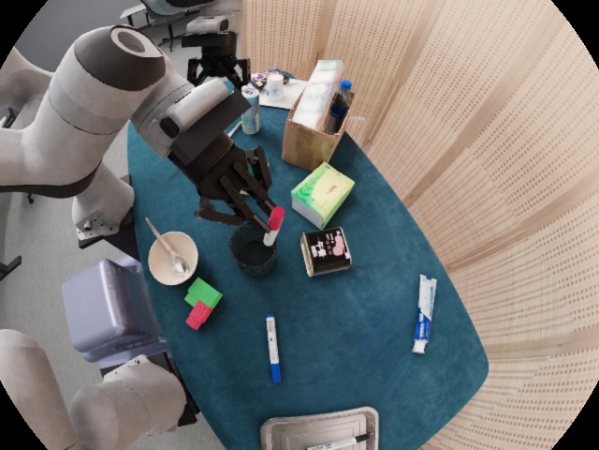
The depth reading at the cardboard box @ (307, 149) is 21.9 inches.
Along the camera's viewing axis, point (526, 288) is 23.1 inches out.
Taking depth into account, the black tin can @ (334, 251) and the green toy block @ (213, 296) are 10.5 inches apart.
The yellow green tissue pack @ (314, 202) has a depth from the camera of 20.5 inches.
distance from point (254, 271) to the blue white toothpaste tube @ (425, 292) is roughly 16.2 inches
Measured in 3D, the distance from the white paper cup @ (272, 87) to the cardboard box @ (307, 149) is 12.6 inches.
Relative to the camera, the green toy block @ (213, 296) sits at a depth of 17.1 inches.
